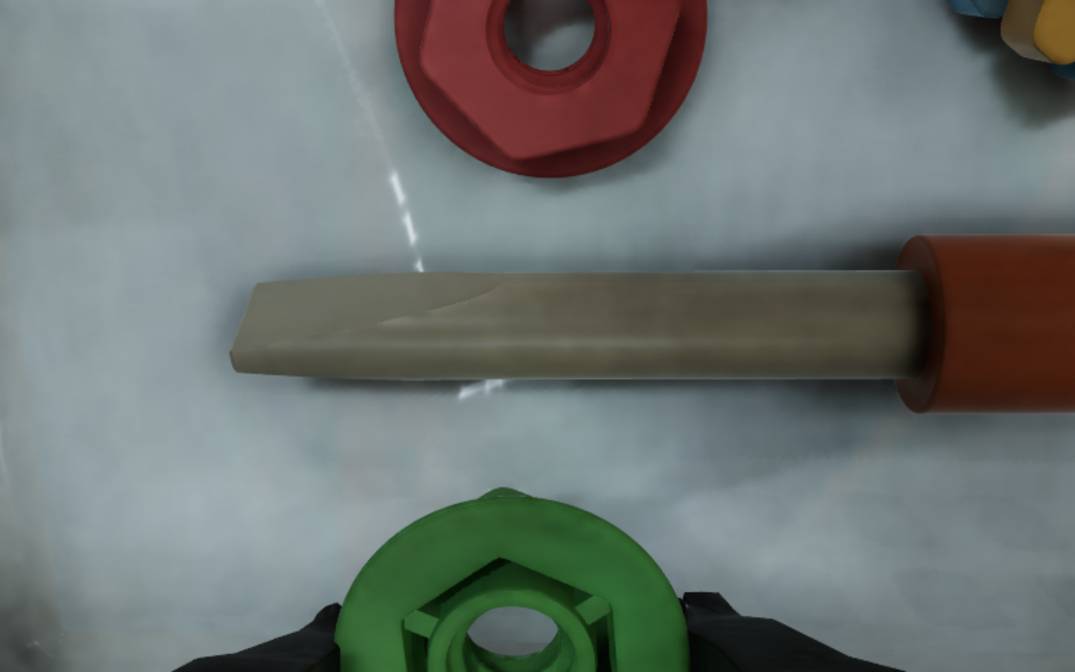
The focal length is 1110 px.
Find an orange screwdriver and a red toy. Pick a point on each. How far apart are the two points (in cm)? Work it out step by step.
Orange screwdriver: at (973, 304), depth ~ 11.5 cm
Red toy: at (624, 87), depth ~ 11.4 cm
Difference across the image ~ 4.3 cm
Depth difference = 11.5 - 11.4 = 0.1 cm
Straight-line distance = sqrt(difference across the image**2 + depth difference**2) = sqrt(4.3**2 + 0.1**2) = 4.3 cm
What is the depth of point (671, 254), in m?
0.13
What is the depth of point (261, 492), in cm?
14.6
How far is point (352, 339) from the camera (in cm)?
12.0
